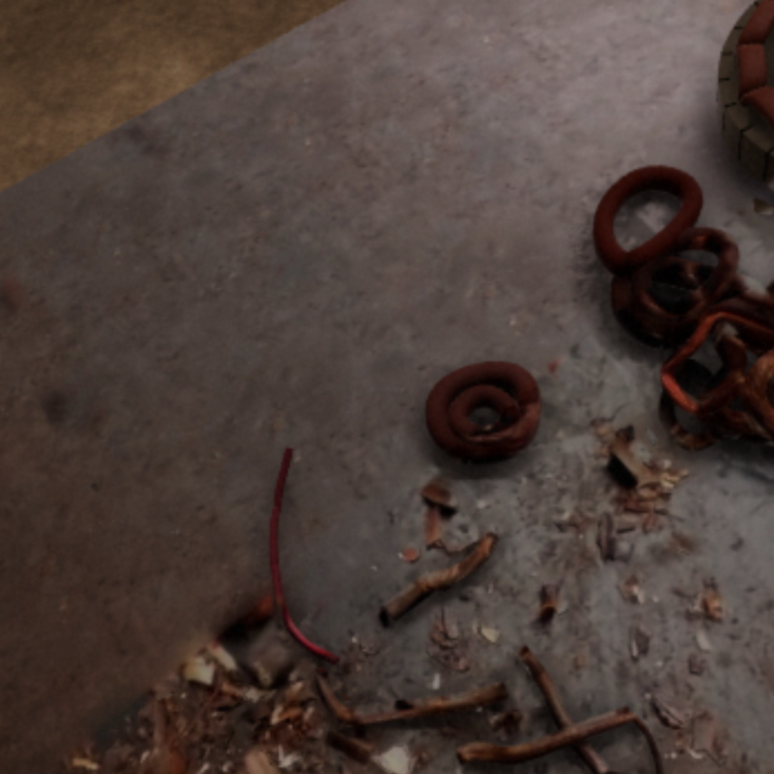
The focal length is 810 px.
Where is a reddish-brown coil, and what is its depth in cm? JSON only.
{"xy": [518, 438], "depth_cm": 31.3}
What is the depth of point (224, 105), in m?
0.425
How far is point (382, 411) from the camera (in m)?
0.339
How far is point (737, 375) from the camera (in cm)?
31.1
